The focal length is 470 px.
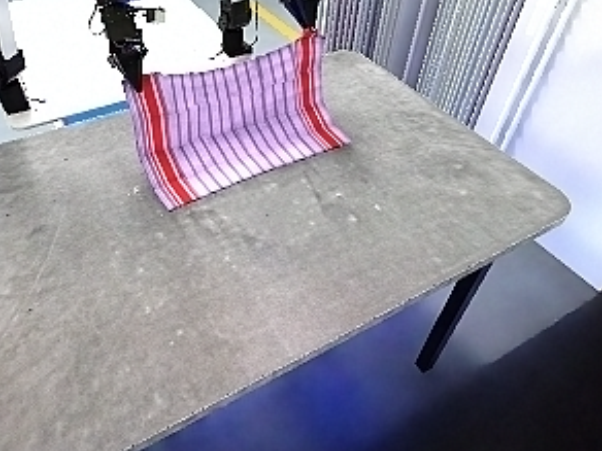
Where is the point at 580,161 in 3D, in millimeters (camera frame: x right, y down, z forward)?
(923, -222, 1703)

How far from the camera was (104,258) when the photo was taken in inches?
32.12

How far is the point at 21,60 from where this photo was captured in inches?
39.73

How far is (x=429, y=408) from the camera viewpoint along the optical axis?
147.4 cm

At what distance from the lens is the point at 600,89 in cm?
155.8

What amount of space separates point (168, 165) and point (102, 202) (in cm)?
15.1

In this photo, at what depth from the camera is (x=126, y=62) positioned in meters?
0.833

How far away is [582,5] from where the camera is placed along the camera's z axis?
150.6 cm

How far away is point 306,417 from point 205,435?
29.6 cm

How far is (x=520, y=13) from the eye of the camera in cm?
167.1

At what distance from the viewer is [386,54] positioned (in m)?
2.297

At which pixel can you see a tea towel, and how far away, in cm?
(287,110), 110.3 cm

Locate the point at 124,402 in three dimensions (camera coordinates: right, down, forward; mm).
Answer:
(-254, 247, 652)

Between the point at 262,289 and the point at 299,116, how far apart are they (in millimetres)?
479
